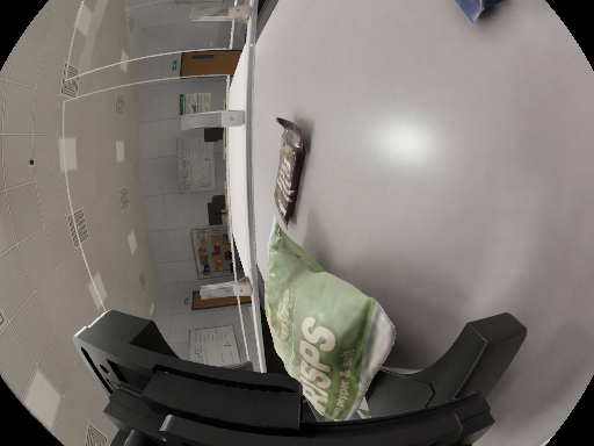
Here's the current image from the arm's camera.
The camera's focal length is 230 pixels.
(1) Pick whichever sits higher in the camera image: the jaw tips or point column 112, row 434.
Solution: the jaw tips
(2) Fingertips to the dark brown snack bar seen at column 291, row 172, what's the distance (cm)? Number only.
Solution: 19.3
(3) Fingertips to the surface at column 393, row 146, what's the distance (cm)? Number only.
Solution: 15.3
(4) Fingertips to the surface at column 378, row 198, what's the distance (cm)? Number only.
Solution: 12.5
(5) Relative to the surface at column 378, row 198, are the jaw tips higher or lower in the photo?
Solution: lower
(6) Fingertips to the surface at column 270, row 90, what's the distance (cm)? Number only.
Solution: 40.1
